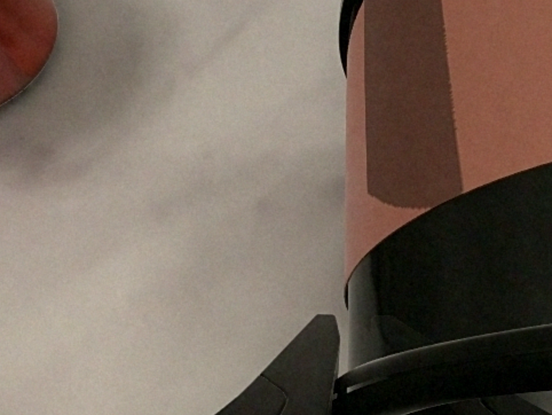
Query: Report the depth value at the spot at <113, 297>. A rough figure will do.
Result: about 6 in
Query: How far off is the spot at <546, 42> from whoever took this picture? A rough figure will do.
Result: about 3 in
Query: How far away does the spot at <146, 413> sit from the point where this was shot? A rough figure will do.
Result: about 5 in
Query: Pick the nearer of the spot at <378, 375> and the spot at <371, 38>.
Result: the spot at <378, 375>
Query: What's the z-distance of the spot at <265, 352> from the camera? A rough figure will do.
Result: about 5 in
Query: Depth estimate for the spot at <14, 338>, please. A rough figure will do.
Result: about 6 in
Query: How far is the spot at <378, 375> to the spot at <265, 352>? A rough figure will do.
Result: about 3 in
